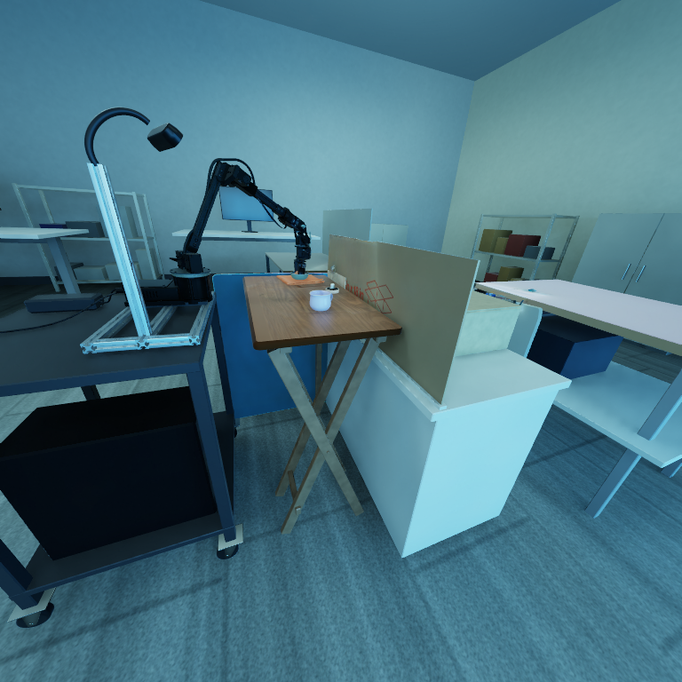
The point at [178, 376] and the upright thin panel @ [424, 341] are 160.4 cm apart.
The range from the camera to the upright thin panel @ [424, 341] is 54.8 cm.
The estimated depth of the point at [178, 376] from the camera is 161.8 cm.
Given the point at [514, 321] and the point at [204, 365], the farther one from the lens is the point at [204, 365].
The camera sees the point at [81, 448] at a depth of 54.0 cm.
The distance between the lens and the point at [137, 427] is 58.4 cm.
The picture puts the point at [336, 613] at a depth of 67.6 cm.
